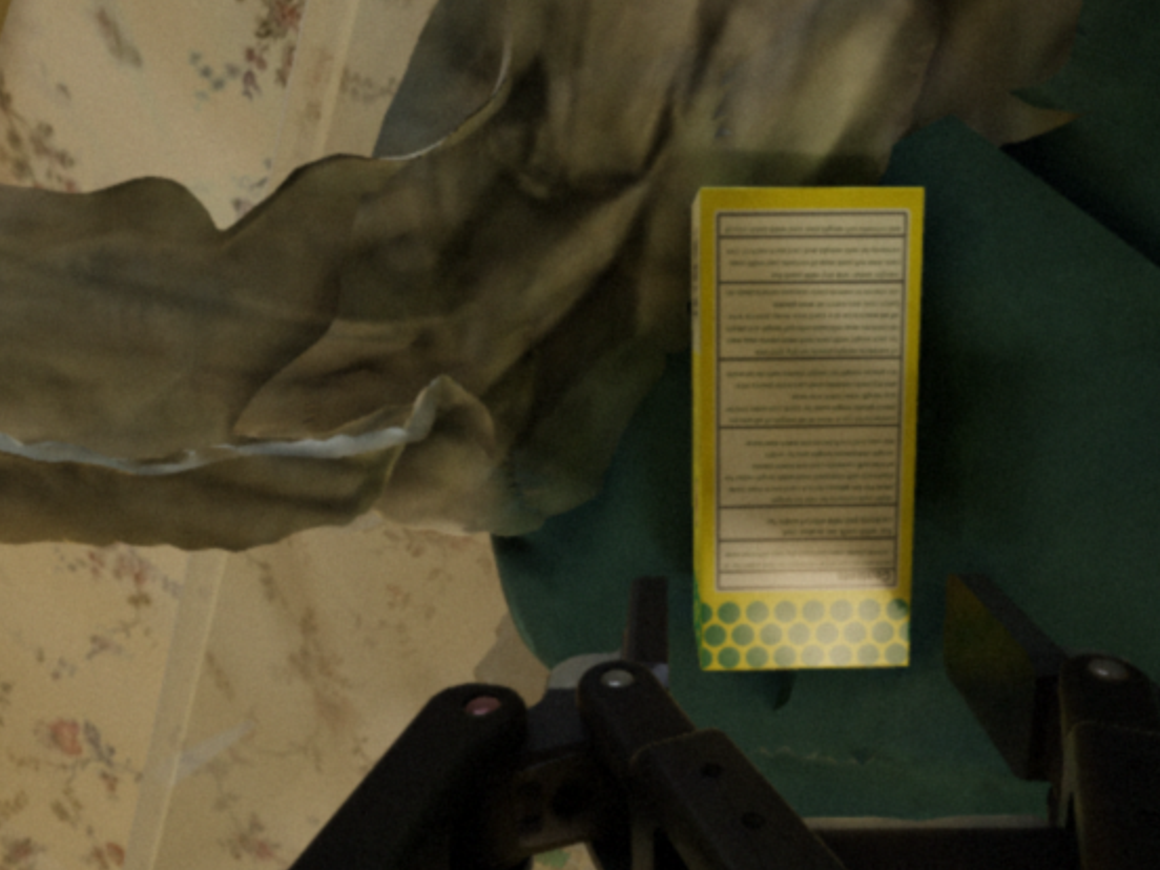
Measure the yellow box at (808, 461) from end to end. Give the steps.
Actual size ≈ 10.0 cm
Edge pixels: (808, 187), (808, 668)
Size in the image = 668 - 187 = 481 px
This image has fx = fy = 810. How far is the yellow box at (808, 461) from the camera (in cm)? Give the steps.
Distance = focal length * actual size / size in the image = 810 * 10.0 / 481 = 16.8 cm
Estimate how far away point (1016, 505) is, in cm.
17.6
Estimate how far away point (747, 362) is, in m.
0.165
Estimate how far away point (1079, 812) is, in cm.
8.6
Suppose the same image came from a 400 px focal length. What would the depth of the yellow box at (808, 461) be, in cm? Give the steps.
Distance = focal length * actual size / size in the image = 400 * 10.0 / 481 = 8.3 cm
